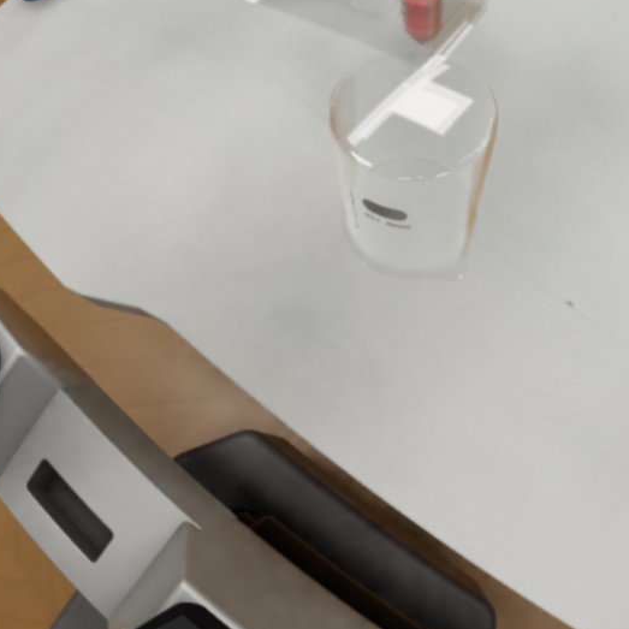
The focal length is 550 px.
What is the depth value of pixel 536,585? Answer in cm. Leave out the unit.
23.4
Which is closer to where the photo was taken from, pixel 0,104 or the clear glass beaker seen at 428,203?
clear glass beaker seen at 428,203
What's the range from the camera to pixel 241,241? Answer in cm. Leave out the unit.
31.2
